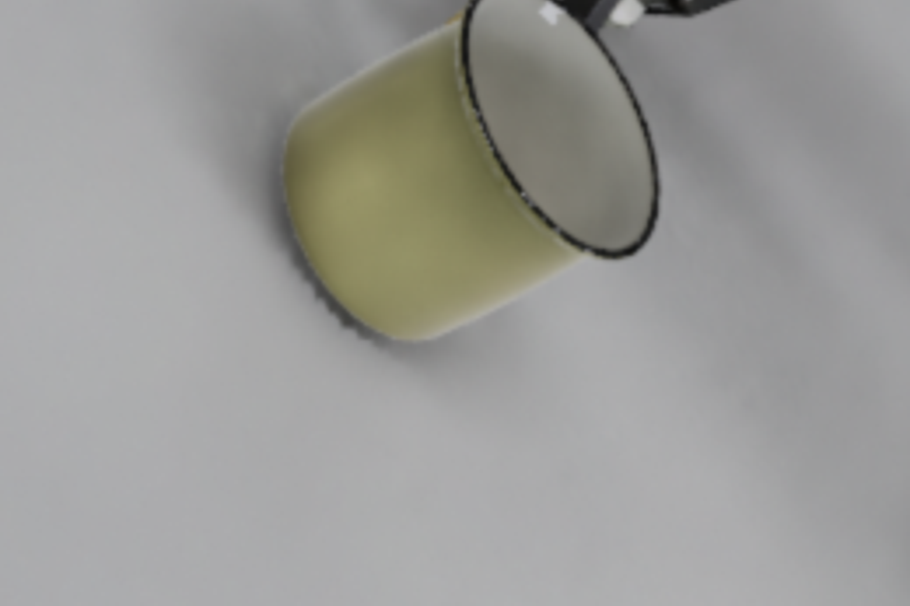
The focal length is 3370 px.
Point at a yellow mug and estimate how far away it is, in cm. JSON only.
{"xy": [453, 187], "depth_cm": 102.6}
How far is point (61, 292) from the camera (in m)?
0.95
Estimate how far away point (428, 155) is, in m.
1.03
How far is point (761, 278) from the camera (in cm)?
132.8
